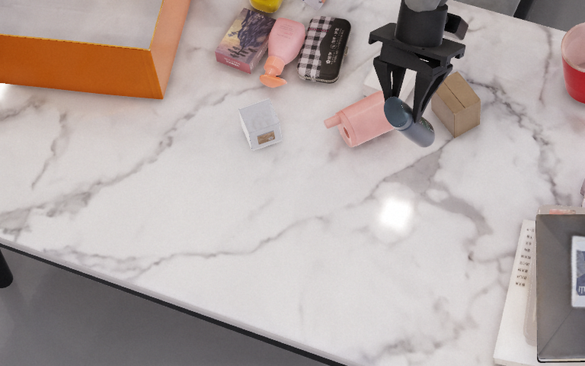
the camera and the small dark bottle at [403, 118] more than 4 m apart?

no

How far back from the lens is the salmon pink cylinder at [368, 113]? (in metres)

about 2.09 m

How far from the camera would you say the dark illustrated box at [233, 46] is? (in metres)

about 2.20 m

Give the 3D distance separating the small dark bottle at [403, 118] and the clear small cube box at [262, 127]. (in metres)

about 0.23 m

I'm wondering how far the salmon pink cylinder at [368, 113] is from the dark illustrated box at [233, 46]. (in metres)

about 0.23 m

